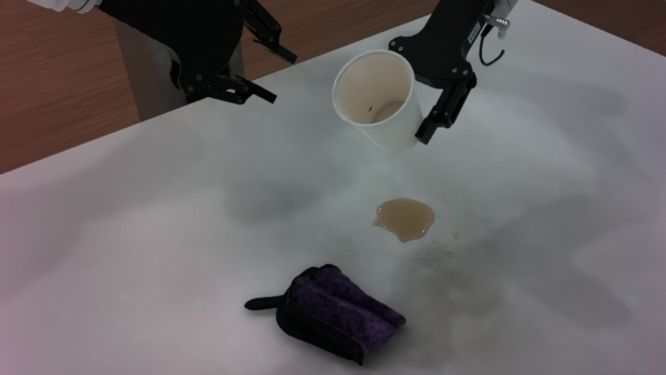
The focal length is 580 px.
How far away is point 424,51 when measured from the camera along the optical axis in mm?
534

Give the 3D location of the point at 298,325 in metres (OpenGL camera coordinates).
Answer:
(-0.033, -0.134, -0.563)

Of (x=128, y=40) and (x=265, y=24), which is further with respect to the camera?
(x=128, y=40)

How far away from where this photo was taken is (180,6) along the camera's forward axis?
1.291 feet

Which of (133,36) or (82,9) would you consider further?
(133,36)

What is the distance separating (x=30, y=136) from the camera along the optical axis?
2049 millimetres

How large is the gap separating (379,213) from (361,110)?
19.5 centimetres

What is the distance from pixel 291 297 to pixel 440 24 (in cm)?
29.8

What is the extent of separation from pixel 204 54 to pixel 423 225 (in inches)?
14.30

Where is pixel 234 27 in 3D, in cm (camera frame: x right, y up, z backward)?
(-7.2, 11.6, -42.0)

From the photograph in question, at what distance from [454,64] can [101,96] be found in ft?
6.593

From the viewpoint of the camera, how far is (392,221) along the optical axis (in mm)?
687

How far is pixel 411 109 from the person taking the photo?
48.2 cm

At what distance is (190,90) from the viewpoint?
0.418 meters

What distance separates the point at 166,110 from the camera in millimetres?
992

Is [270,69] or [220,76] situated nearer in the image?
[220,76]

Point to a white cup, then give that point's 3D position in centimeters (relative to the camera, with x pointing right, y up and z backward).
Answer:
[388, 78], at (5.0, 9.8, -52.0)

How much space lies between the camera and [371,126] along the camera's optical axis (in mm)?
467
